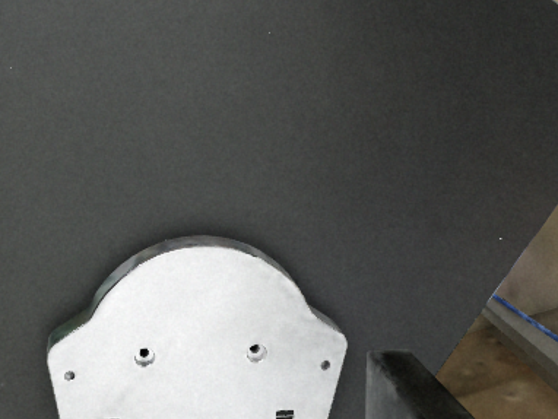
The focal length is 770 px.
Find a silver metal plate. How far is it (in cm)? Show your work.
Position in the image: (145, 345)
Edge pixels: (46, 355), (344, 355)
Size in the image = 344 - 46 = 298 px
Real size: about 18.7 cm
Depth = focal length * real size / size in the image = 770 * 18.7 / 298 = 48.3 cm
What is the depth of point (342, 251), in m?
0.504
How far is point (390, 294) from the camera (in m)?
0.516
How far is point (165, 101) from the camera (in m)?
0.467
